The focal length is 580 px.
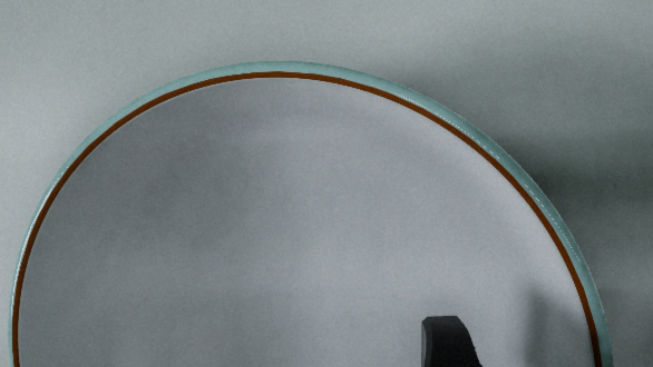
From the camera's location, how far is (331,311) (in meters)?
0.156

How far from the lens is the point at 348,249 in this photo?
152 mm

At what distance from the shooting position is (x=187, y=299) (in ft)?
0.520

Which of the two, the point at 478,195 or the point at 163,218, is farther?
the point at 163,218

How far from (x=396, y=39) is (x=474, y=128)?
0.168ft

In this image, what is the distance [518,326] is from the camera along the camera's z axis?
0.132m

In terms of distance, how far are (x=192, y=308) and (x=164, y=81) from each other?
0.064m

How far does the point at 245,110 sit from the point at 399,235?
0.049 m

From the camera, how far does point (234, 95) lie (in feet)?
0.402

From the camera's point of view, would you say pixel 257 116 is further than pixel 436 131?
Yes

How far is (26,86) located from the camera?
17.3 cm

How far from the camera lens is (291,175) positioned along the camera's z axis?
0.480ft

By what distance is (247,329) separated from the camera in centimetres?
16.0

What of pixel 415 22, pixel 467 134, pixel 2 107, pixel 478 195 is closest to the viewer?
pixel 467 134

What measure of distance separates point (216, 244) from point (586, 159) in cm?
9.6

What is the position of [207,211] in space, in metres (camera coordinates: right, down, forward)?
(-0.031, 0.007, 0.152)

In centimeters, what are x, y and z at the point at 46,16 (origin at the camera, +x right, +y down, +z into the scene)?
(-8.1, -4.9, 16.9)

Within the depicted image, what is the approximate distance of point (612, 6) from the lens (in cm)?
13.6

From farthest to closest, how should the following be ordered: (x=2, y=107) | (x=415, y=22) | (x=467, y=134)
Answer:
(x=2, y=107)
(x=415, y=22)
(x=467, y=134)

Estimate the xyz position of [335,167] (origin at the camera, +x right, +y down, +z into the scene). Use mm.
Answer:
(2, -4, 142)

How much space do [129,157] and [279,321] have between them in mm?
60

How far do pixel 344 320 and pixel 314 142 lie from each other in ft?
0.163

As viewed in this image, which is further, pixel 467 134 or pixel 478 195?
pixel 478 195
